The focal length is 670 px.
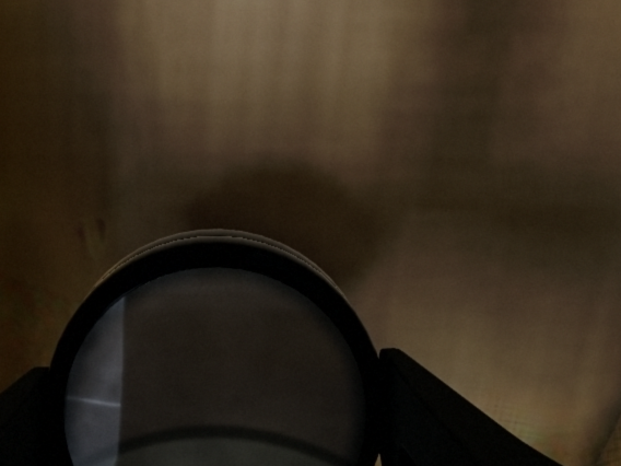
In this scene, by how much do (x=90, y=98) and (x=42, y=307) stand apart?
0.180 feet

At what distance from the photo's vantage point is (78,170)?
148 millimetres

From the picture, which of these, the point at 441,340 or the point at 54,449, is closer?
the point at 54,449

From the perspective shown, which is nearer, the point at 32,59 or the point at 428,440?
the point at 428,440

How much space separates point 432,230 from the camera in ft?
0.492

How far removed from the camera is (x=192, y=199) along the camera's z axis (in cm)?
15.0

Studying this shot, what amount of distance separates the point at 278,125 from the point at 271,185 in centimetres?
1.4

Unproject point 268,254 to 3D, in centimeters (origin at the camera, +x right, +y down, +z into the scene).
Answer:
(-0.6, 0.3, 10.1)

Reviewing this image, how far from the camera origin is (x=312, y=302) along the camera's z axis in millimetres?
102

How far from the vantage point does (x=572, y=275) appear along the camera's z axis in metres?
0.152

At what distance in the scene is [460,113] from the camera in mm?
141

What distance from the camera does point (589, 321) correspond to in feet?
0.511

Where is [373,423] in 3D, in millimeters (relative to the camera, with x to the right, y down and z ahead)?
(9, 29, 107)

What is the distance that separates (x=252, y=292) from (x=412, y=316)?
0.216 ft

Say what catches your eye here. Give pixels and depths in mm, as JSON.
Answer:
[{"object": "round black-rimmed disc", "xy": [224, 432], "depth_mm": 103}]

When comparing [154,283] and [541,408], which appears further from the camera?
[541,408]

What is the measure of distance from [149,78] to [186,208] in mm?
31

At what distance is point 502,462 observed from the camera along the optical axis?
0.074 metres
